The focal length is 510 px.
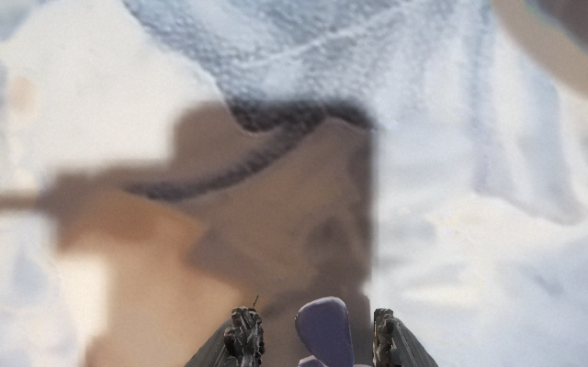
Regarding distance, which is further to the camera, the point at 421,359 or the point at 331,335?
the point at 331,335

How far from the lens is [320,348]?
114 mm

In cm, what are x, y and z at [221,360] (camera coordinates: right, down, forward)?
(-1.1, 2.6, 7.5)

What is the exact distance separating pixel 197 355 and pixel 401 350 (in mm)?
31

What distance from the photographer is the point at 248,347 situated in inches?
3.44

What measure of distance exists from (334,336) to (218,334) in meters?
0.039

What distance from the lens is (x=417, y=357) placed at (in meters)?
0.077

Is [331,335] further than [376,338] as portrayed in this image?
Yes

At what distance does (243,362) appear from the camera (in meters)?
0.080

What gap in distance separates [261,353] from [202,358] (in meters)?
0.027

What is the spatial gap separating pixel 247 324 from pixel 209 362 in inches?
0.53

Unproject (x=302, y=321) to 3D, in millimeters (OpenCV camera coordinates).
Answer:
(2, 31, 114)

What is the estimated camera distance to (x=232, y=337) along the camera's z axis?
0.253 ft

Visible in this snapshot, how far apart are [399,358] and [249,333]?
0.082 feet

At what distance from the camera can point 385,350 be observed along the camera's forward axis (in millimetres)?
84

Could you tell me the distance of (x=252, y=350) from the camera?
0.091 m

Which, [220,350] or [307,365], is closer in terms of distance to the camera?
[220,350]

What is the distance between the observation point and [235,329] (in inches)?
3.14

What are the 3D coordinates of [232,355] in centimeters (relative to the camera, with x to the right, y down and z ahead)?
(-0.9, 2.6, 7.7)

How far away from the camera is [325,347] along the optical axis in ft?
0.375

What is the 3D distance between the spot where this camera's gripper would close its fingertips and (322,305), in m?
0.015

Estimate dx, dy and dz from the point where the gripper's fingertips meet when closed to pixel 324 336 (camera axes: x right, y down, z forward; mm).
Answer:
(3, 5, 15)
